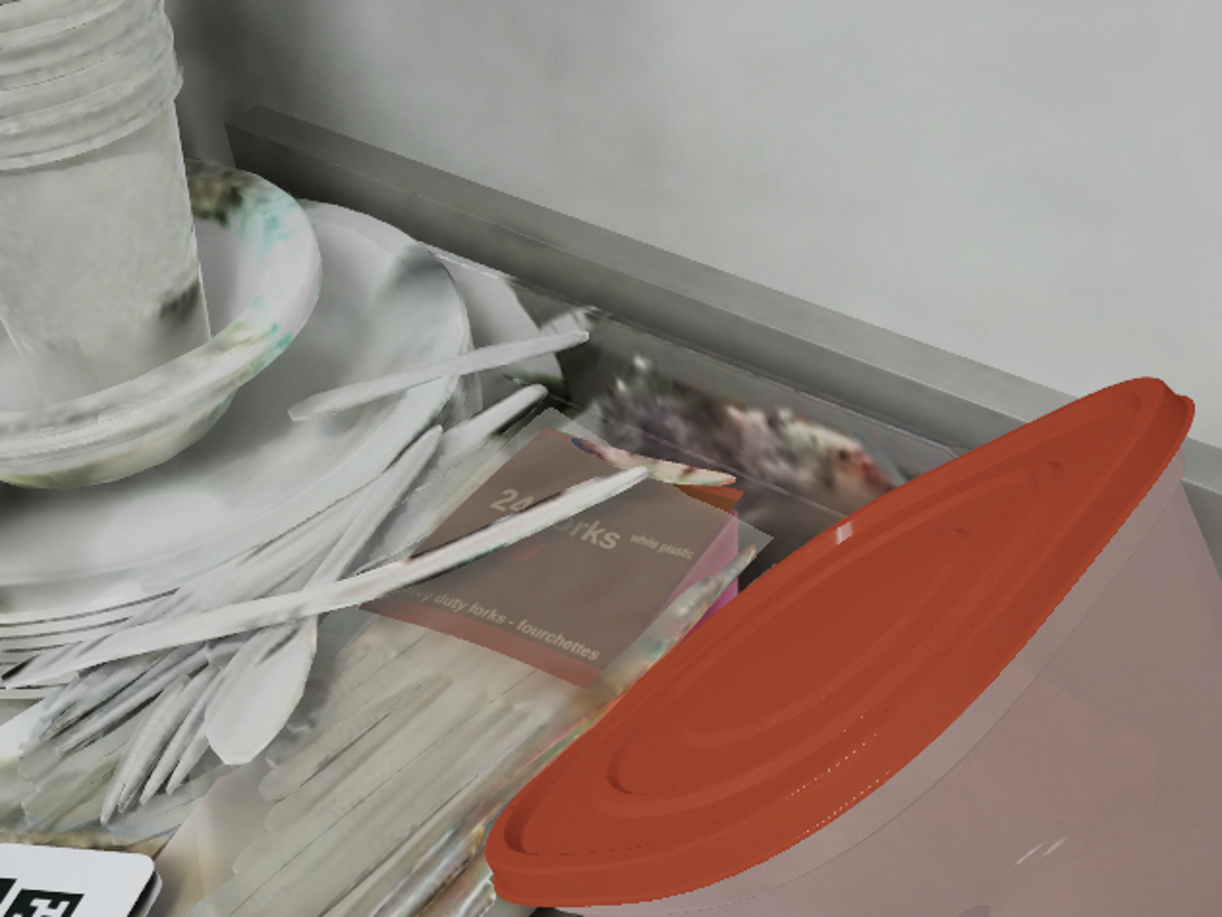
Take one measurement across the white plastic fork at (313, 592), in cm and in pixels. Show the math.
Real span ≈ 15.4 cm
Edges: (8, 689), (602, 501)
Span in the image = √((602 - 8)² + (689 - 501)²) = 623 px
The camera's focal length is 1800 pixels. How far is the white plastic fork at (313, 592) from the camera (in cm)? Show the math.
Distance = focal length · real span / span in the image = 1800 · 15.4 / 623 = 44.5 cm
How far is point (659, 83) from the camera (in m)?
0.554
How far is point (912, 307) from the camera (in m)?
0.539
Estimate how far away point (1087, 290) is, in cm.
49.3
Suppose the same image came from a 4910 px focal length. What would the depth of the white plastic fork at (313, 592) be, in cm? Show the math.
Distance = focal length · real span / span in the image = 4910 · 15.4 / 623 = 121.4 cm
